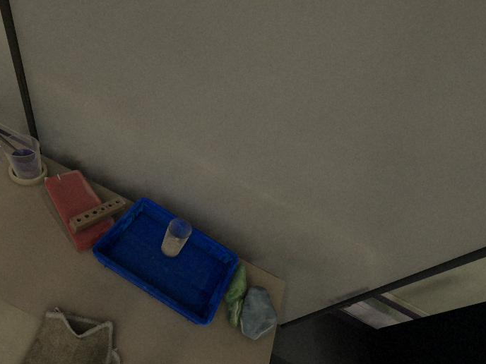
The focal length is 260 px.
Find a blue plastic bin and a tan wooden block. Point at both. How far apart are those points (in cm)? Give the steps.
Blue plastic bin: at (132, 235), depth ≈ 78.5 cm
Tan wooden block: at (80, 222), depth ≈ 68.2 cm
Offset across the image ≈ 11.9 cm
Depth offset = 78.5 − 68.2 = 10.3 cm
Straight-line distance = √(offset across the image² + depth offset²) = √(11.9² + 10.3²) = 15.7 cm
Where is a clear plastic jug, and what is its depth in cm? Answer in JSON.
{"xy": [32, 166], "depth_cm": 73.9}
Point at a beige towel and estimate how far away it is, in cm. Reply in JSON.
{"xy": [56, 360], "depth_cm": 53.1}
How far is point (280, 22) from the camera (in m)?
0.480
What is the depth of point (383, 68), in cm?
48.5
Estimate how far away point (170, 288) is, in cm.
73.1
